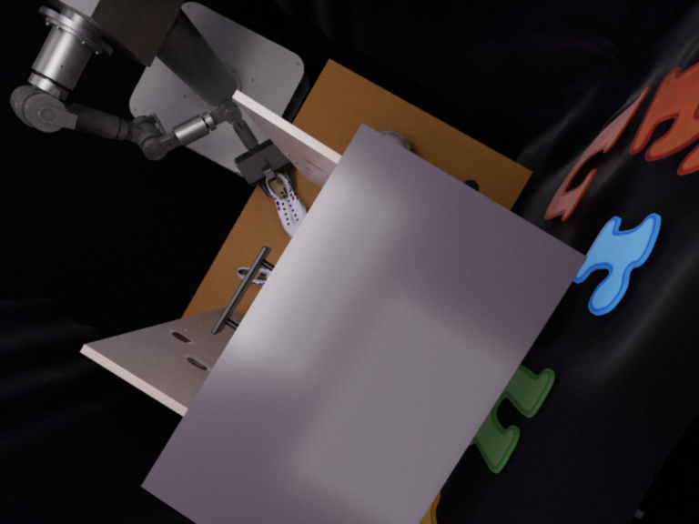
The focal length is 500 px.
For my depth test, please say which of point (193, 307) and the shoe cabinet near (372, 426) is the farther object.

point (193, 307)

What's the range from the camera to point (60, 310)? In metres, please. Just the number.

2.49

Is point (369, 516) farther from the camera than point (60, 369)? Write 1 for yes and 0 for no.

0

quick q: point (533, 191) farther from cam than point (182, 207)? Write 1 for yes and 0 for no.

0

what is distance between the shoe cabinet near (372, 426) and point (349, 66)
In metres, please. Just the number.

2.15

i need the depth for point (349, 66)
In metres, please. Just the number.

2.44

how far is point (182, 207) from point (533, 191) in real life
In metres, please. Just the number.

1.63

